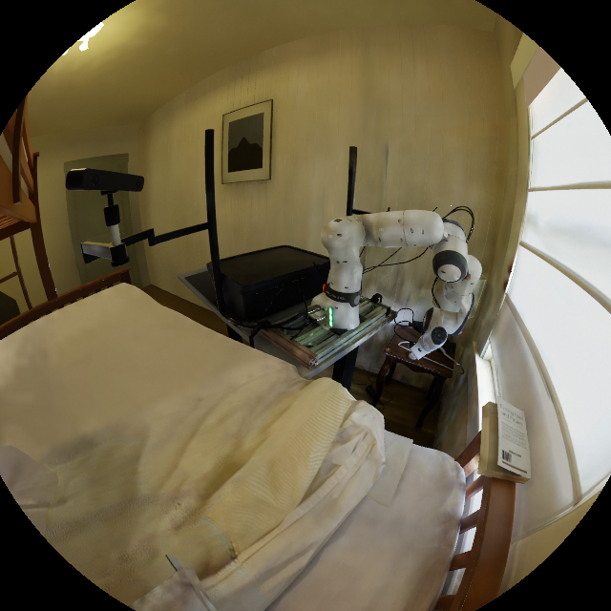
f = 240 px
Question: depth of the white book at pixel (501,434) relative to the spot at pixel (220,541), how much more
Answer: Just about 7 cm.

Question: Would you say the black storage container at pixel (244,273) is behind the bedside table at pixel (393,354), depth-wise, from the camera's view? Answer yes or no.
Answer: No.

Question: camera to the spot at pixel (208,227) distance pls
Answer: The spot at pixel (208,227) sits about 82 cm away.

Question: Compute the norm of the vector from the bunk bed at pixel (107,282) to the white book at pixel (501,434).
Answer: My estimate is 200 cm.

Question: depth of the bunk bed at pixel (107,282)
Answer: The camera is 124 cm from the bunk bed at pixel (107,282).

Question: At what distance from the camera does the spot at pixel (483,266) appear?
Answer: I'd estimate 115 cm.

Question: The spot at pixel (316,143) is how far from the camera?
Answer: Depth: 137 cm.

